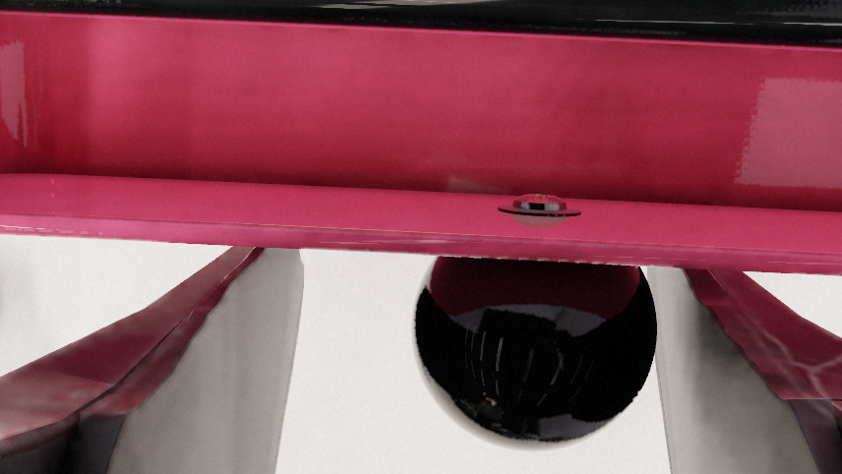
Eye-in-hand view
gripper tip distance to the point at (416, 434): 0.159 m
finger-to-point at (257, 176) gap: 0.031 m
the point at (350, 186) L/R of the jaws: Left
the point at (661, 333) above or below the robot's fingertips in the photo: Below
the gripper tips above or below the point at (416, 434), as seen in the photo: Above
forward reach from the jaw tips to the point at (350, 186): 0.005 m
